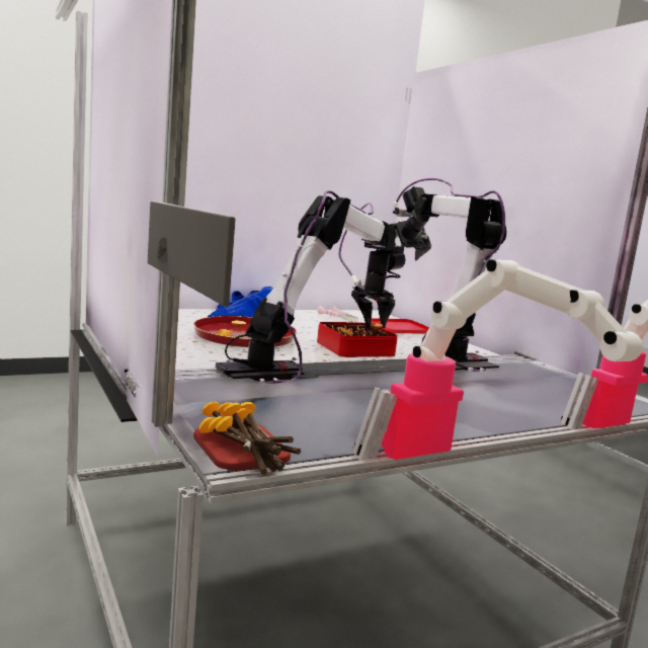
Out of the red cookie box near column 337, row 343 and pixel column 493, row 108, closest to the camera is the red cookie box near column 337, row 343.
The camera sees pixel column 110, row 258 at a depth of 1.54 m.
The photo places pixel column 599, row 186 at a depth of 1.66 m.
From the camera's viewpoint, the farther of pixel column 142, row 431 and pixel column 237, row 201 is pixel column 142, row 431.
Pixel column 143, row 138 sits 1.18 m from the camera.
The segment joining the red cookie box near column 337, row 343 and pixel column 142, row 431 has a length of 1.66 m.
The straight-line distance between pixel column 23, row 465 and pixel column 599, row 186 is 2.38 m.
